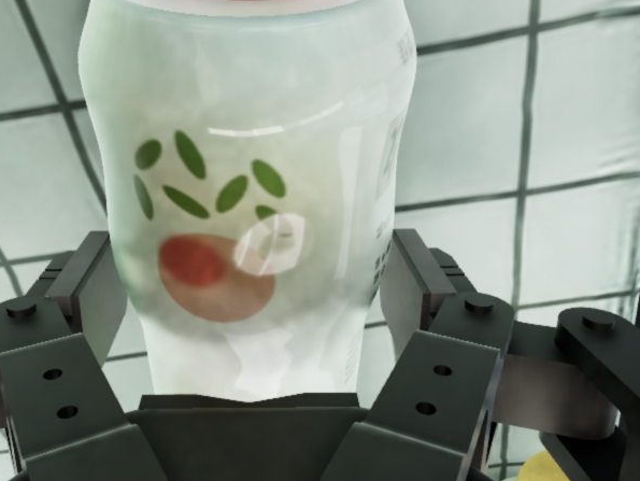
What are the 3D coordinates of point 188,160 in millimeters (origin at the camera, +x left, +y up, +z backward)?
(20, 12, -94)

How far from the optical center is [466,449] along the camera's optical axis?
0.238ft

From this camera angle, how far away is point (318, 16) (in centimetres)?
8.7

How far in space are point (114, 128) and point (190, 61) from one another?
1.9 cm

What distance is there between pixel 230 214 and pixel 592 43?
99 mm

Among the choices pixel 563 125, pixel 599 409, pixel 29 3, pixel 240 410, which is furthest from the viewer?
pixel 563 125

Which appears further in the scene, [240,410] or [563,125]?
[563,125]

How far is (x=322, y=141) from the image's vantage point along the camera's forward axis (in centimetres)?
9.4

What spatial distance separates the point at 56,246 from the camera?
0.18 meters

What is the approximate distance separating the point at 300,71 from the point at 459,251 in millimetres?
110

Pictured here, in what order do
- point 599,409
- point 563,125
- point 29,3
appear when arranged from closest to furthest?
point 599,409 < point 29,3 < point 563,125

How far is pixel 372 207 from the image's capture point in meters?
0.11

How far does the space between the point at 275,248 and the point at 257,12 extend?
0.04 meters

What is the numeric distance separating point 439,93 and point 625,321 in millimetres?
67

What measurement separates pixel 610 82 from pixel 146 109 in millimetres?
116

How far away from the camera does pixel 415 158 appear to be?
0.16 meters

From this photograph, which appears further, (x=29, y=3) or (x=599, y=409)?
(x=29, y=3)

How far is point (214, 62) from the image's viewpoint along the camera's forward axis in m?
0.09

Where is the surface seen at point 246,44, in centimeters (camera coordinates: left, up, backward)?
(1.0, 2.7, -8.6)

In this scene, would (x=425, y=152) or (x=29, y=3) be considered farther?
(x=425, y=152)

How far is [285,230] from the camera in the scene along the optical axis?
10.4 cm

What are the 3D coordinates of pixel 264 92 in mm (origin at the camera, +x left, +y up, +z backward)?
(8, 21, -88)

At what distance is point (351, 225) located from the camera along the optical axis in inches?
4.38
